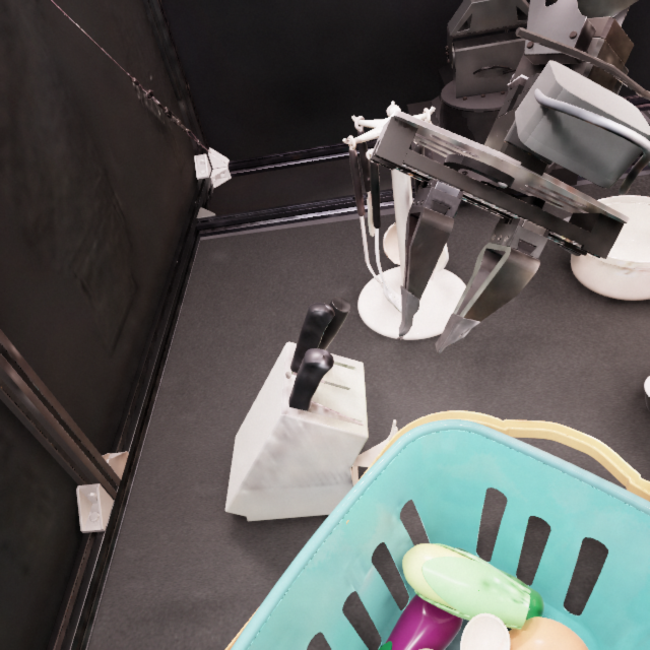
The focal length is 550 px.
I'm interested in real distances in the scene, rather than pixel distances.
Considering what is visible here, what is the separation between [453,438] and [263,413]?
14.3 centimetres

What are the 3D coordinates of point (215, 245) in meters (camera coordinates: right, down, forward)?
(-0.152, -0.111, 0.774)

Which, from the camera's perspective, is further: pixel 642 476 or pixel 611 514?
pixel 642 476

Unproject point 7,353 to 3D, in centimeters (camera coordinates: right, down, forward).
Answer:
(-21.2, 1.9, 37.1)

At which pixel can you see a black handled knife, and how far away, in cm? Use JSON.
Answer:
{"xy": [311, 325], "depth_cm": 36.5}

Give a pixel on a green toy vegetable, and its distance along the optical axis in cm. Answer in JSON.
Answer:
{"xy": [440, 564], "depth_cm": 34.3}

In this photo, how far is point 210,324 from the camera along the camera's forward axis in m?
0.652

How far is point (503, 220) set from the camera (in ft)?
1.134

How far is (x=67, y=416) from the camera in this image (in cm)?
42.2

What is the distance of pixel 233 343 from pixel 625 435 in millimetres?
393

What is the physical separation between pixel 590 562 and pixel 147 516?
1.157ft

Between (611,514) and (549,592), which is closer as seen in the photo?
(611,514)

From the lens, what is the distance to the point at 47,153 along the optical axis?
0.481 metres

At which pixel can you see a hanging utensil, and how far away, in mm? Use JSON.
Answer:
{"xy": [352, 151], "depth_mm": 482}

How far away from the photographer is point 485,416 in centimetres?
35.2

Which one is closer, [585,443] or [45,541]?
[585,443]

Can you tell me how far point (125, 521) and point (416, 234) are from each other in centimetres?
35.7

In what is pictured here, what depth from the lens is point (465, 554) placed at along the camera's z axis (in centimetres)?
35.3

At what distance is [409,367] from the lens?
55.3 centimetres

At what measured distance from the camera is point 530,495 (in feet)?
1.104
